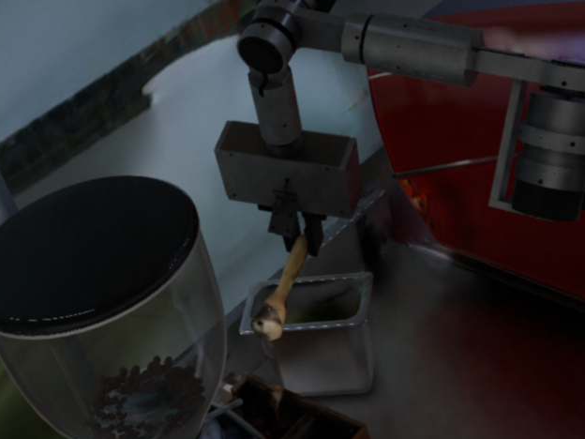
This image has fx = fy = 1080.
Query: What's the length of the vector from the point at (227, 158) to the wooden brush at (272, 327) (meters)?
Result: 0.19 metres or so.
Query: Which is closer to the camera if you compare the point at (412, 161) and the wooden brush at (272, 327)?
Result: The wooden brush at (272, 327) is nearer.
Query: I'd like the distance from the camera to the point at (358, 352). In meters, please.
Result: About 1.47 metres.
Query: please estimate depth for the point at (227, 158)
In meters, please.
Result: 1.12 metres from the camera.
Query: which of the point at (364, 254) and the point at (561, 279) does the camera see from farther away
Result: It's the point at (364, 254).
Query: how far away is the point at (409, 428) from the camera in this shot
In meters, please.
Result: That's 1.45 metres.
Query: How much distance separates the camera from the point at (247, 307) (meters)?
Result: Around 1.49 metres.
